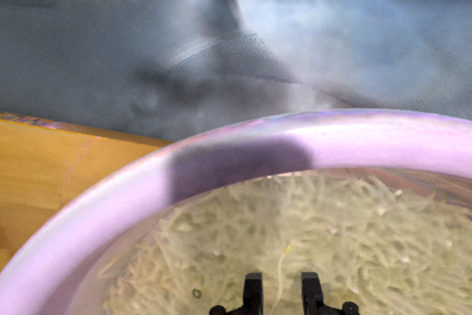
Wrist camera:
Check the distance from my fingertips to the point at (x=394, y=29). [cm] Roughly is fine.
19 cm.
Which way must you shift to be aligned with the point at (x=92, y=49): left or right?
Left.
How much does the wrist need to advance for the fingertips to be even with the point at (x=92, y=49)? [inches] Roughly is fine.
4 in.
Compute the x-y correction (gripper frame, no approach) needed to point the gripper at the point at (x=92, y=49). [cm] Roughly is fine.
Left: 13 cm, up: 12 cm.
